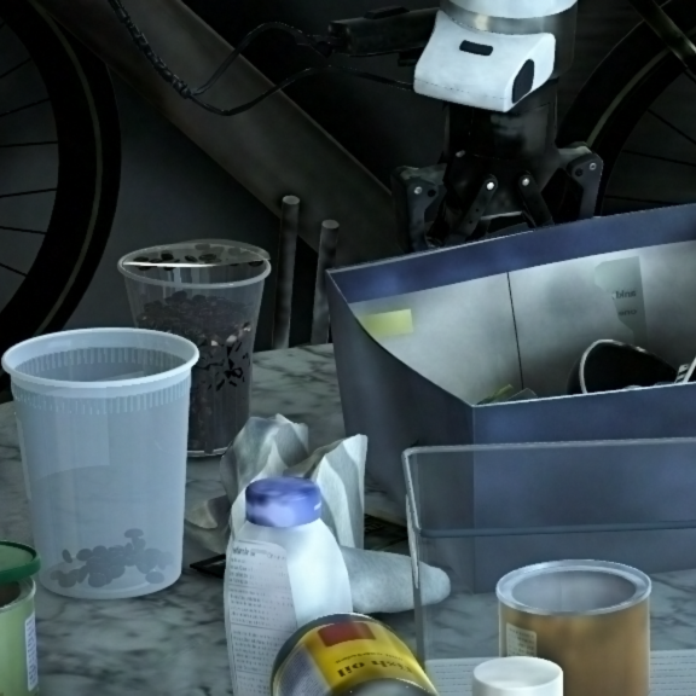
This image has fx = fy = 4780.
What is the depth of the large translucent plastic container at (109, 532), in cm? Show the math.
Real size ≈ 16.9 cm
Opposite edges: (100, 327), (100, 599)
Size in the image = 599 - 327 = 272 px
Depth = focal length × real size / size in the image = 4780 × 16.9 / 272 = 297.0 cm
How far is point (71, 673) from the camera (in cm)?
268.9
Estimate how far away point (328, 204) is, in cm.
495.6
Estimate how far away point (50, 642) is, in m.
2.739
